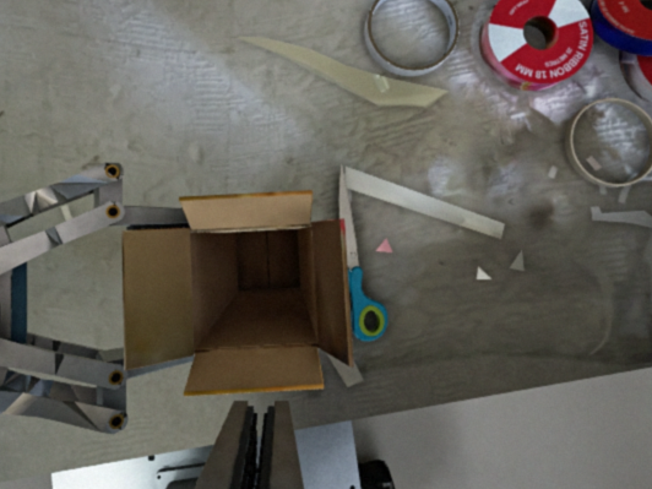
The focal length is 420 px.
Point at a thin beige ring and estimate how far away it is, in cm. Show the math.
Pixel: (628, 104)
Edges: (612, 98), (612, 187)
Apparent size = 187 - 98 = 89 px
True size ≈ 8.1 cm
Depth = focal length * true size / apparent size = 420 * 8.1 / 89 = 38.2 cm
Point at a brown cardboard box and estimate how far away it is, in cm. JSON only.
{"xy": [261, 299], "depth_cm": 30.4}
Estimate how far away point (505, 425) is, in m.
1.06
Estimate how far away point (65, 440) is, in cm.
35.2
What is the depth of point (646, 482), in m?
1.05
